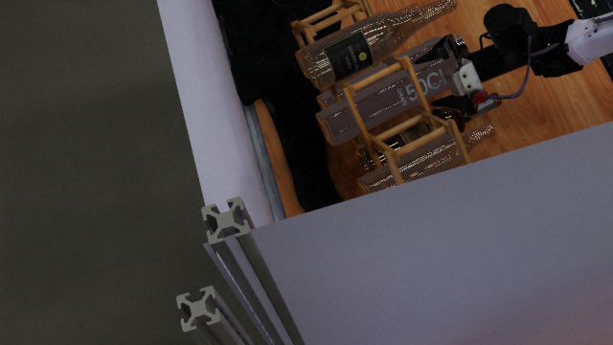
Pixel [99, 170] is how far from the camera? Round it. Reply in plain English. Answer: Its depth is about 2.6m.
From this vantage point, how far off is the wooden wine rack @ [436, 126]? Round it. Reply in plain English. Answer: Around 1.4m.
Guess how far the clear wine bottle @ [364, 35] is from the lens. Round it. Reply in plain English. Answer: 1.4m, roughly.
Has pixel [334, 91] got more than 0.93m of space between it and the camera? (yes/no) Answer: yes
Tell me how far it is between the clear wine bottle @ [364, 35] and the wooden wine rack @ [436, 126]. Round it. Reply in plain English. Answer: The distance is about 0.2m.
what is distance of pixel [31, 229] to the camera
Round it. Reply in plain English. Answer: 2.5m.
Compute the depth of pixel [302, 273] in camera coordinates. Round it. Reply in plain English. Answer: Looks like 0.7m.
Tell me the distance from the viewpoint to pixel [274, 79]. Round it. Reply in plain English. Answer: 1.7m.
